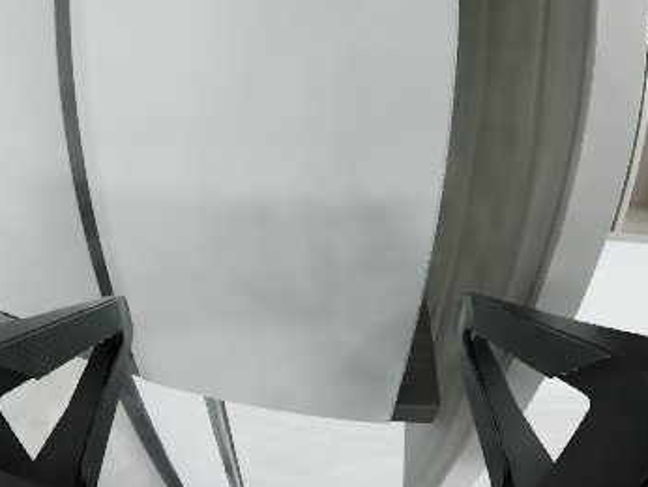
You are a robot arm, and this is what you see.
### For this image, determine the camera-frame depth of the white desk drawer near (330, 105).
Approximately 0.102 m

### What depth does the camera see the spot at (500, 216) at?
Approximately 0.126 m

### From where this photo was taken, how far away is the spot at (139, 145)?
Approximately 0.114 m

